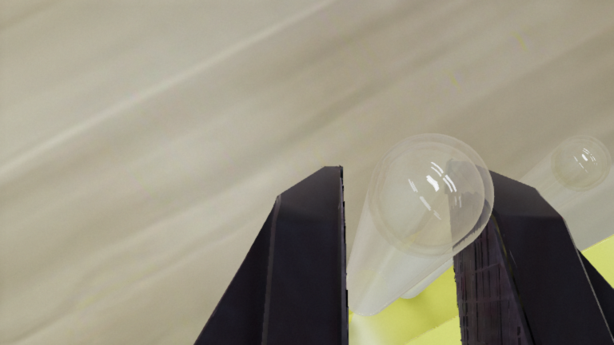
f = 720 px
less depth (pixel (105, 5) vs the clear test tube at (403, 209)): The clear test tube at (403, 209).
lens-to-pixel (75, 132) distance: 0.35 meters.
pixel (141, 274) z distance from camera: 0.33 meters.
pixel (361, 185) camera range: 0.34 meters.
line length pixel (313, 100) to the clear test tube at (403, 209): 0.28 meters.
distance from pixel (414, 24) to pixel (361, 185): 0.09 meters.
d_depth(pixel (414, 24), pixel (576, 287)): 0.29 meters.
